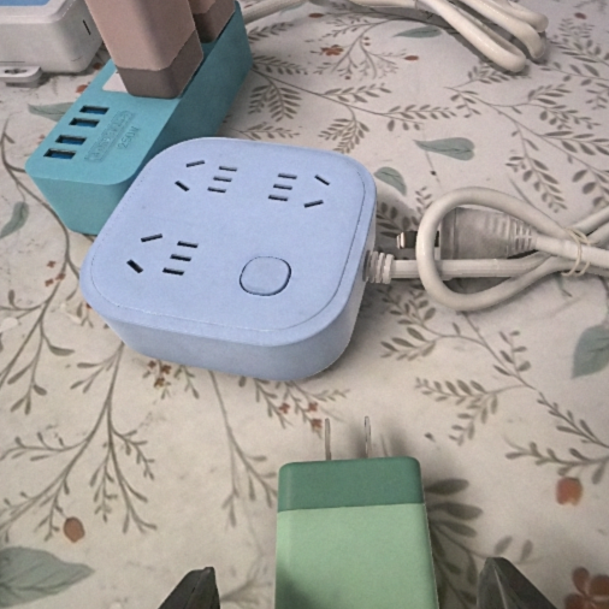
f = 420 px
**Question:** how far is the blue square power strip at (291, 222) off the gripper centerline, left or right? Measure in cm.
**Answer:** Left by 1.6 centimeters.

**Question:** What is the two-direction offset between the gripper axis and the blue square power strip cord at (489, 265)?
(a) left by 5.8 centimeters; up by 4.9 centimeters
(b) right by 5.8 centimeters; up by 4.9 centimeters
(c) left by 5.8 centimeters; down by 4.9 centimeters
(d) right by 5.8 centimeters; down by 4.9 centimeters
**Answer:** b

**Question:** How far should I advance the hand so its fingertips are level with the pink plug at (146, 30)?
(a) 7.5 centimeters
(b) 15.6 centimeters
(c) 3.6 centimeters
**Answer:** b

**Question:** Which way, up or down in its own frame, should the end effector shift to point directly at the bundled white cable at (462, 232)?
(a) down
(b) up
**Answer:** b

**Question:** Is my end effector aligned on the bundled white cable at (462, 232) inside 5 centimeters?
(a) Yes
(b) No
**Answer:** b

